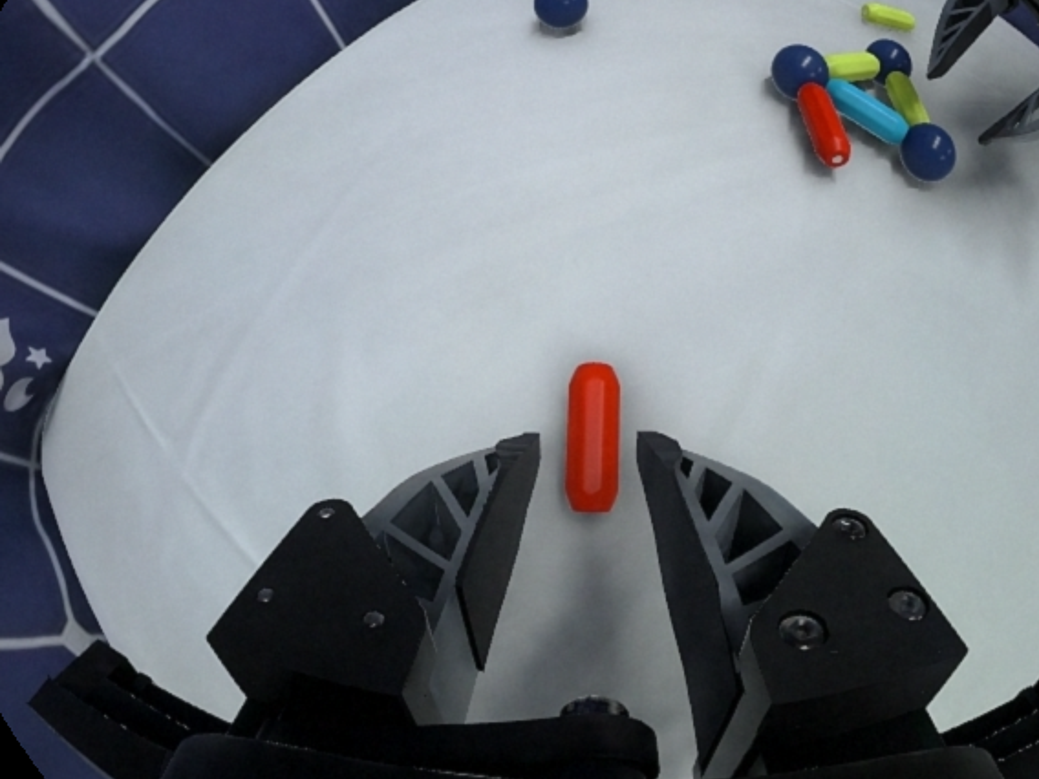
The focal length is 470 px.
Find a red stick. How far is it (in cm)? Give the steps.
Position in the image: (593, 436)
Endpoints: (592, 362), (592, 511)
Size in pixels = 511 - 362 = 149 px
Physical size ≈ 5.1 cm
Distance from the camera = focal length · physical size / size in pixels = 470 · 5.1 / 149 = 16.1 cm
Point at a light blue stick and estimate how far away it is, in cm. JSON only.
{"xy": [895, 127], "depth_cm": 19.4}
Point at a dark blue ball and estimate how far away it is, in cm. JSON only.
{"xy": [549, 0], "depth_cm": 22.5}
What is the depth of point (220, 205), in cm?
21.9
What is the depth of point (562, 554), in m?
0.159
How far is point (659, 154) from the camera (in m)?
0.214
